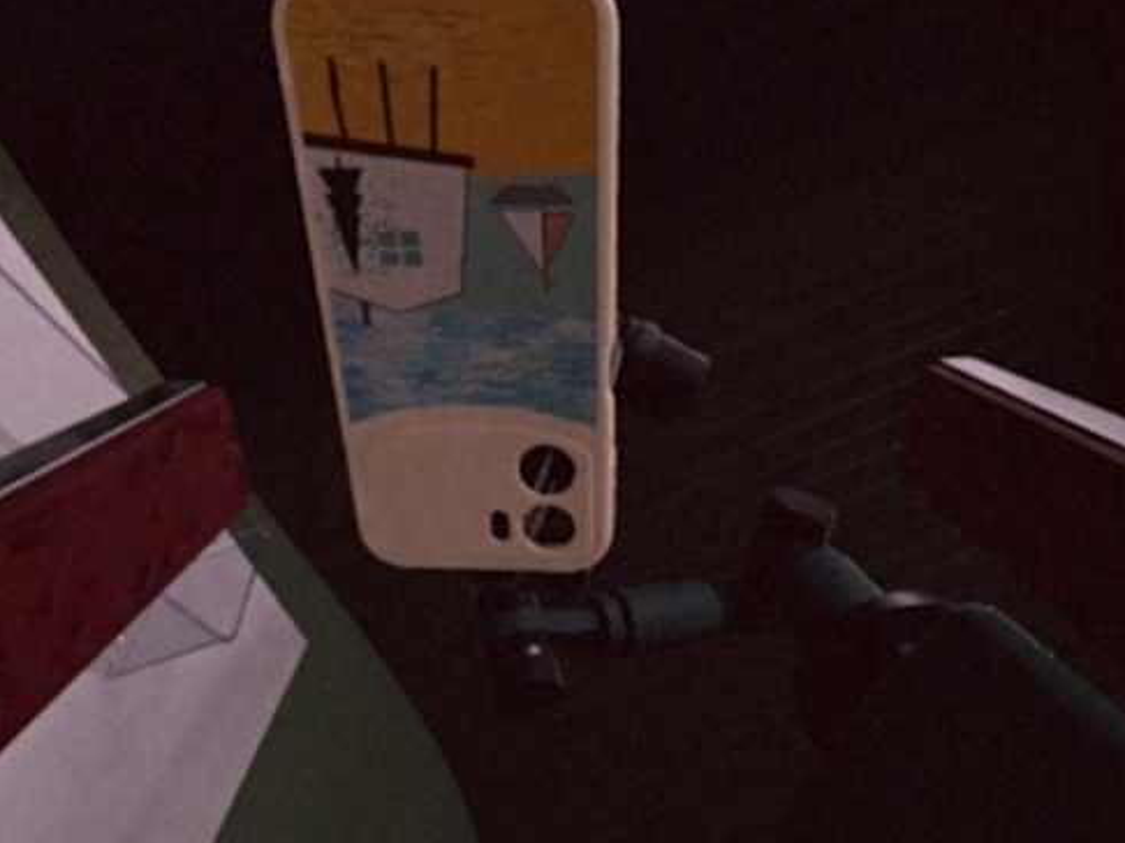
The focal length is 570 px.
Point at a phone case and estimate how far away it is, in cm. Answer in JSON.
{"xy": [438, 353], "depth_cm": 15.8}
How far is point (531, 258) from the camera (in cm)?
14.7
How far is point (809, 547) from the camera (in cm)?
60.5
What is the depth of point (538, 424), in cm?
16.4
